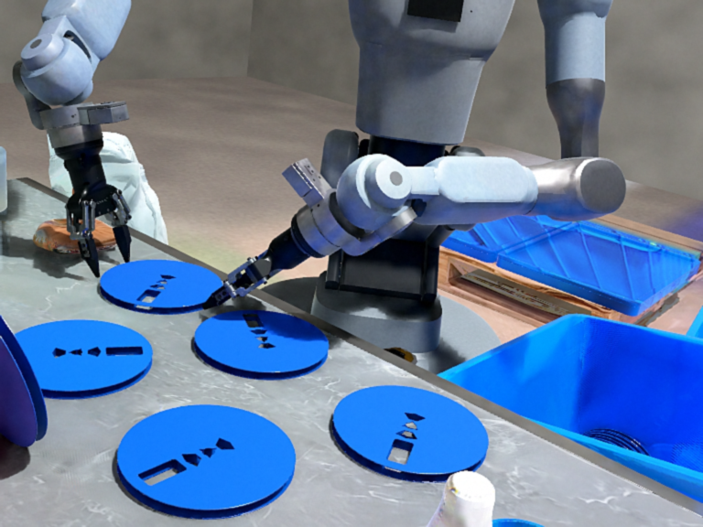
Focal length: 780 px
the spot at x=594, y=267 depth (from camera) - 2.38 m.
more distant: the spot at x=84, y=337 or the spot at x=655, y=428 - The spot at x=655, y=428.
the spot at x=484, y=28 depth from viewpoint - 1.14 m.
distance camera to the spot at x=600, y=338 - 1.40 m.
straight-line distance the spot at x=600, y=338 to the spot at x=149, y=518 - 0.94 m.
the spot at x=79, y=484 distance from lens - 0.74 m.
the spot at x=79, y=484–the spot at x=484, y=28 distance - 0.82 m.
